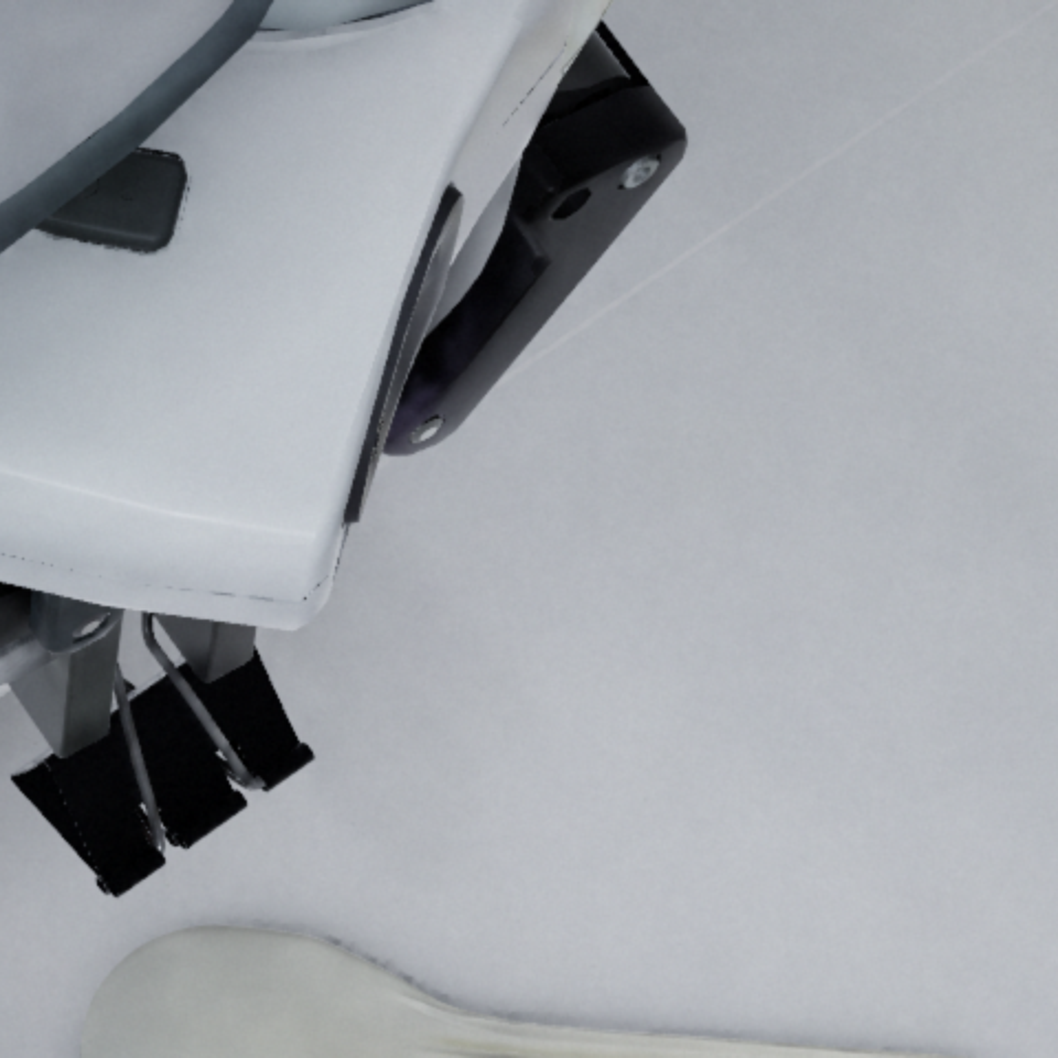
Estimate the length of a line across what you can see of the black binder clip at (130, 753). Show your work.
Real size: about 3.4 cm
Edges: (44, 815), (262, 661)
Apparent size = sqrt((262 - 44)^2 + (815 - 661)^2) = 267 px
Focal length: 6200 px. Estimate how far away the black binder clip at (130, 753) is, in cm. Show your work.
Distance from the camera = focal length * real size / apparent size = 6200 * 3.4 / 267 = 79.0 cm
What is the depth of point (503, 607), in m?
0.941
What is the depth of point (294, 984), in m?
0.898
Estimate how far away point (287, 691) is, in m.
0.929
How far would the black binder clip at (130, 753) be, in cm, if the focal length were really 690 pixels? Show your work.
Distance from the camera = focal length * real size / apparent size = 690 * 3.4 / 267 = 8.8 cm
